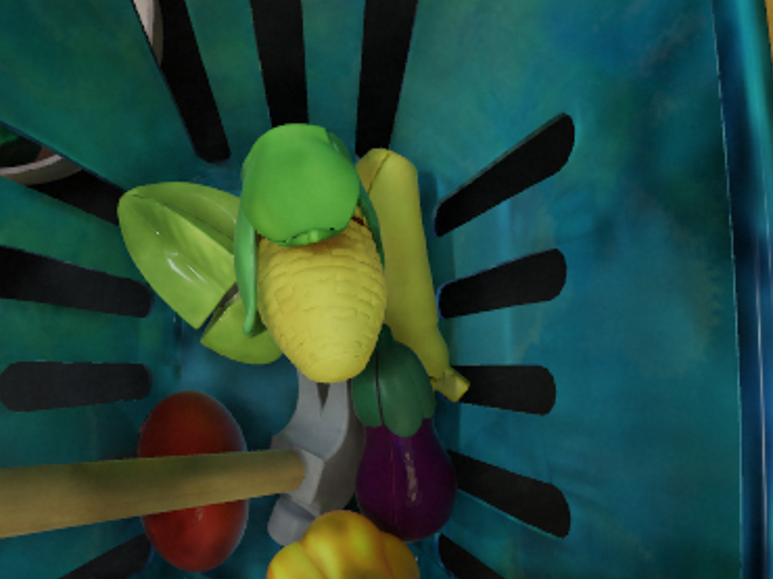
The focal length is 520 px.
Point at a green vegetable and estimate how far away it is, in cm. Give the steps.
Location: (191, 270)
Edges: (173, 309), (179, 182)
Apparent size = sqrt((179 - 173)^2 + (309 - 182)^2) = 127 px
Real size: about 4.5 cm
Distance from the camera = focal length * real size / apparent size = 520 * 4.5 / 127 = 18.4 cm
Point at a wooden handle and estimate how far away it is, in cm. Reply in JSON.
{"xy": [303, 483], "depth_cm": 18.0}
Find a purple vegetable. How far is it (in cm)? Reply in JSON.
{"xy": [423, 475], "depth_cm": 17.0}
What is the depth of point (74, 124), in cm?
16.3
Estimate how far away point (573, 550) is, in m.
0.131
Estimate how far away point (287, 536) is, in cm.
18.7
